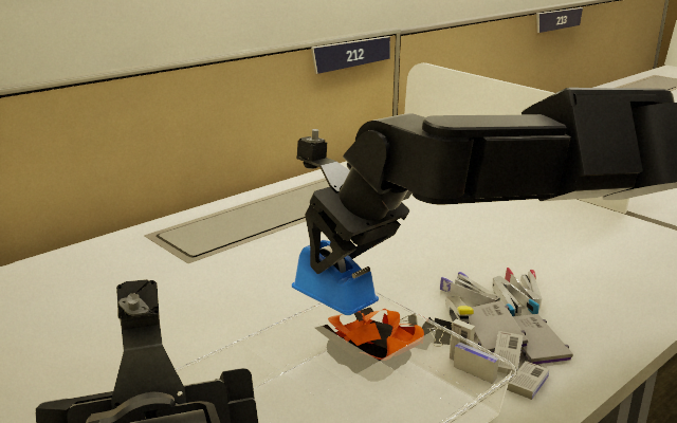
depth to the blue tape dispenser at x=334, y=290:
79.9 cm
distance the staple pack at x=530, y=374 to the blue tipped stapler at x=512, y=297:
17.2 cm
less depth (the staple pack at x=530, y=374 vs the purple tipped stapler at x=474, y=291):
The staple pack
depth reading for the blue tipped stapler at x=512, y=297:
99.1 cm
distance from camera to the point at x=507, y=280:
106.0 cm
